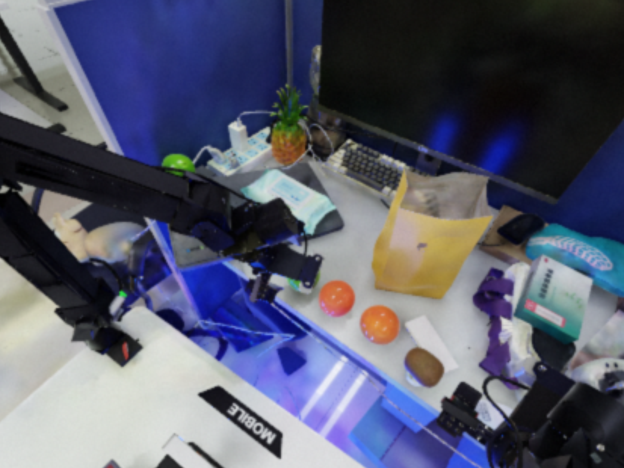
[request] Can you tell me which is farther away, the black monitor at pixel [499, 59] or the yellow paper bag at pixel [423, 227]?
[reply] the black monitor
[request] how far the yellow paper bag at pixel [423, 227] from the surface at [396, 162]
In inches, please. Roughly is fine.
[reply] 19 inches
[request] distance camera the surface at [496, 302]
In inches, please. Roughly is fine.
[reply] 27 inches
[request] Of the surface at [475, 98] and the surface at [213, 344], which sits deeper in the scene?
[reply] the surface at [213, 344]
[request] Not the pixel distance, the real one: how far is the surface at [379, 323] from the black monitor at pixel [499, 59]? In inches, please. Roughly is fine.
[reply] 21 inches
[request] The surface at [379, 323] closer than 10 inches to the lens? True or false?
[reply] false
